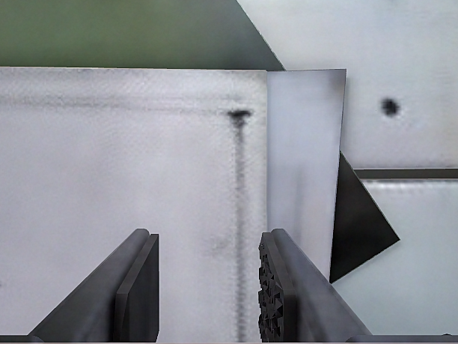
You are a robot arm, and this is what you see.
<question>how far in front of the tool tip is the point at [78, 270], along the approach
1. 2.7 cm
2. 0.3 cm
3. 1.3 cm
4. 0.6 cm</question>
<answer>1</answer>
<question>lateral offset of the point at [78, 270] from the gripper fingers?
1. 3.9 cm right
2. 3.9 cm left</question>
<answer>2</answer>
